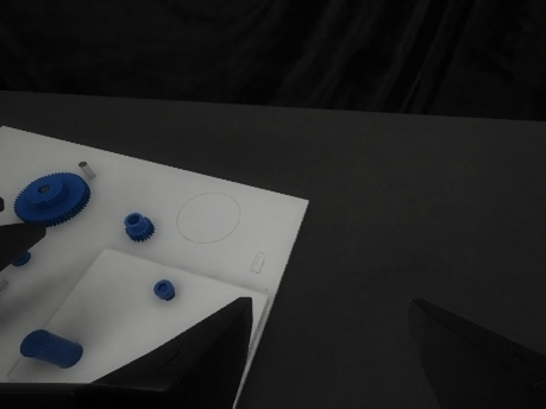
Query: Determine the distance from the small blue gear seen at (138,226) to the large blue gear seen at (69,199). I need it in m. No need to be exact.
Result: 0.09
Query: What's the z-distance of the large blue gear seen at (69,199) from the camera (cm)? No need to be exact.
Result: 33
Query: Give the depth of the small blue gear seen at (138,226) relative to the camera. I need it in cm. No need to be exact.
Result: 29
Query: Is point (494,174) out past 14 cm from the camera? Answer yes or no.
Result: yes
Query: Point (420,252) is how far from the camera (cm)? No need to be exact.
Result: 28
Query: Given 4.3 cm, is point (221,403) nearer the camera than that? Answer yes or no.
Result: no
